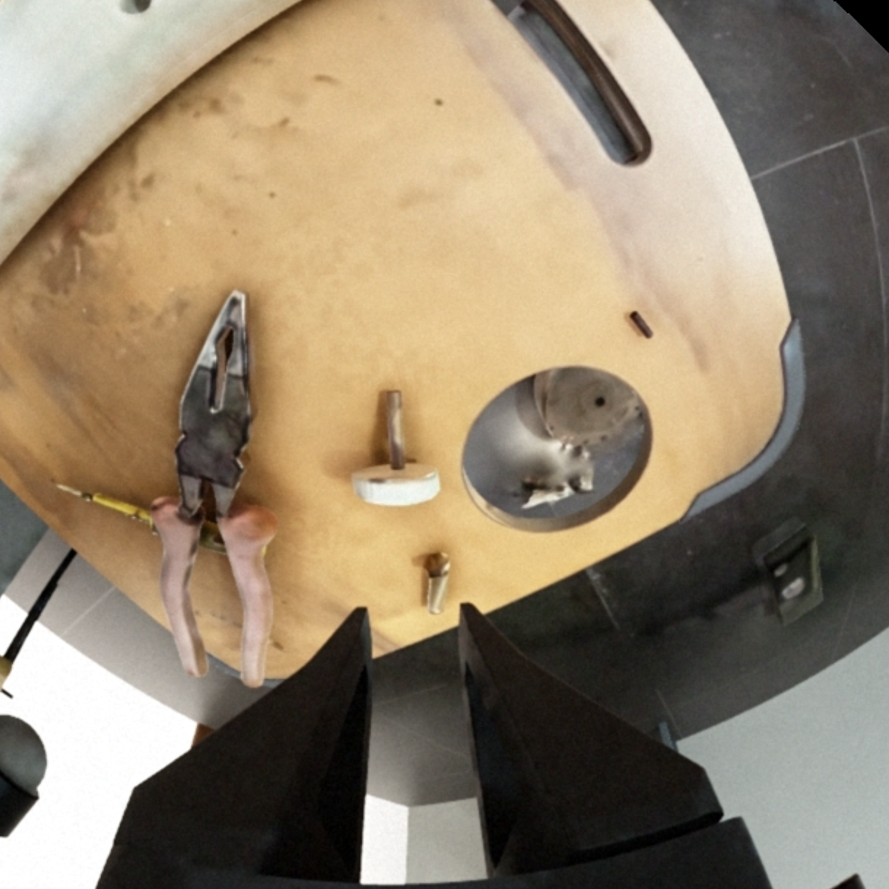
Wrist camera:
Measured from the fingertips, the white disc at (x=406, y=485) is 53 millimetres away.
The alignment correction needed for the pink handled pliers at (x=205, y=450) in the tool frame is 76 millimetres to the left and 25 millimetres up.
Centering the claw on the spot at (x=450, y=205) means moving it 12 millimetres to the right and 106 millimetres up.
Laterally, the spot at (x=320, y=556) lies away from the gripper tips by 43 millimetres to the left.
Projected onto the approach axis, the distance from the fingertips to the pink handled pliers at (x=205, y=450) comes to 61 millimetres.
The arm's lateral step to align the jaws with the spot at (x=616, y=145) is 73 millimetres to the right.
